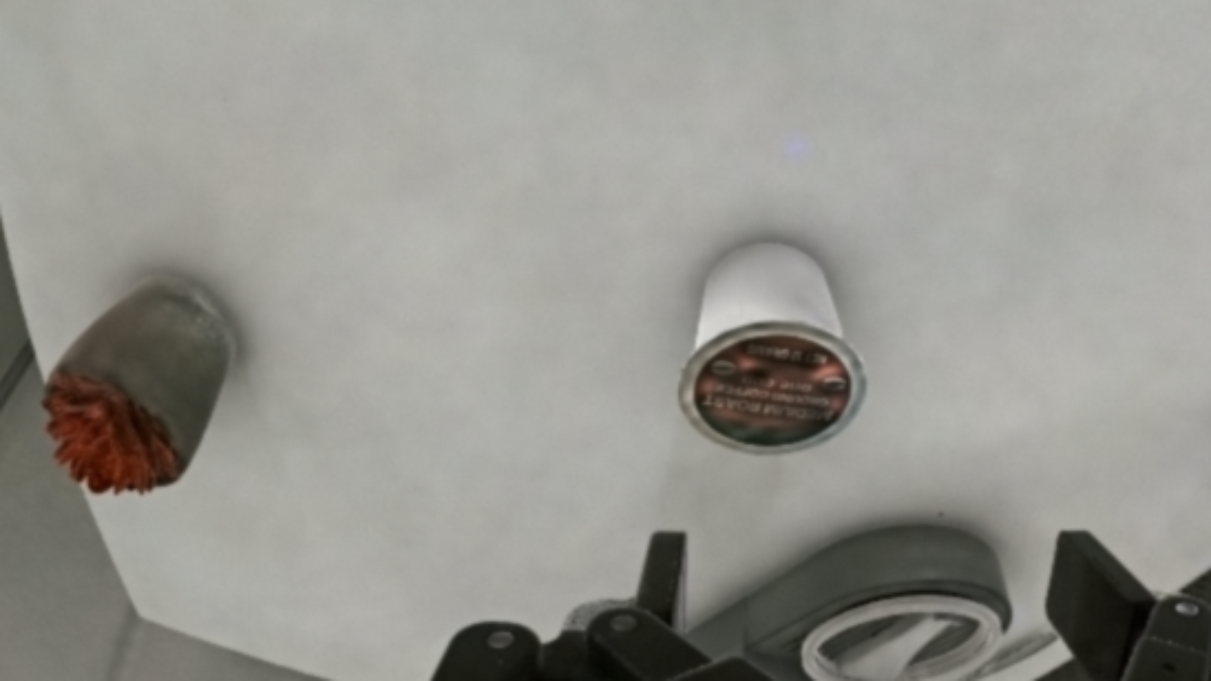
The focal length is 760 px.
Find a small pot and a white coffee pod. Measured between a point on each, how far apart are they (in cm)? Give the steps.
Small pot: at (146, 359), depth ~ 19.1 cm
White coffee pod: at (739, 388), depth ~ 19.6 cm
Offset in the image plane ~ 18.5 cm
Depth offset = 19.6 - 19.1 = 0.5 cm
Distance = sqrt(offset in the image plane**2 + depth offset**2) = sqrt(18.5**2 + 0.5**2) = 18.5 cm
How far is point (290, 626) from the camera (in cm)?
41.9
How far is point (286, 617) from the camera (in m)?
0.410
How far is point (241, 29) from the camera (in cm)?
15.6
